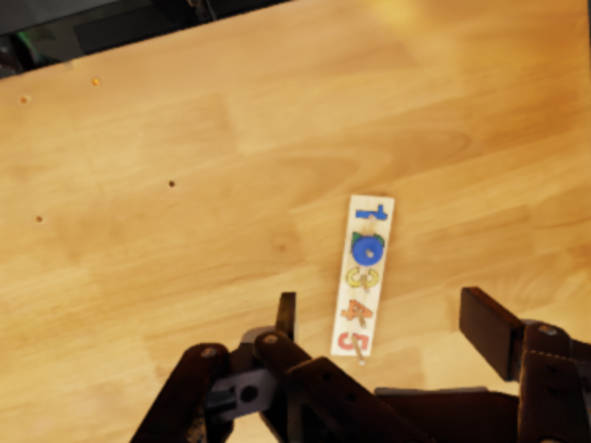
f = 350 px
| farther from lens, the spot at pixel (83, 153) or the spot at pixel (498, 319) | The spot at pixel (83, 153). |
| distance camera to the spot at pixel (574, 246) | 45.9 centimetres. |
| depth reading for the spot at pixel (115, 332) | 44.9 centimetres. |
| the spot at pixel (7, 408) distance to camera | 46.5 centimetres. |
| the spot at pixel (261, 254) observed depth | 43.7 centimetres. |
| range to the spot at pixel (363, 137) | 41.1 centimetres. |
| d(the spot at pixel (498, 319), the spot at pixel (363, 137)) | 31.8 centimetres. |
| 3D dist the spot at pixel (7, 408) to the spot at pixel (574, 246) | 78.2 centimetres. |
